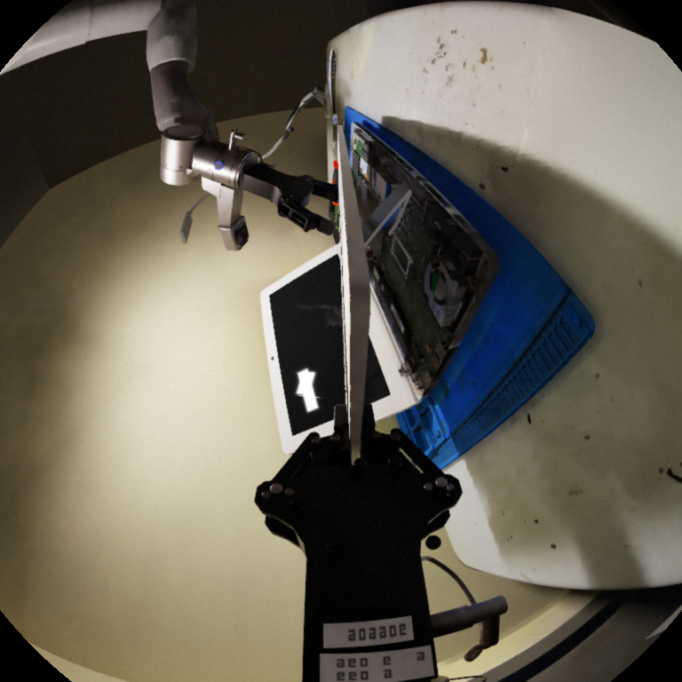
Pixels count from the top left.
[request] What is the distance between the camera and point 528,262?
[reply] Around 5.6 inches.
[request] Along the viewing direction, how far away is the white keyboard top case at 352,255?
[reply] Around 3.3 inches.
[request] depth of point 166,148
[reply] Around 12.2 inches.
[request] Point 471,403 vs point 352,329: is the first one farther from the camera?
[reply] Yes.
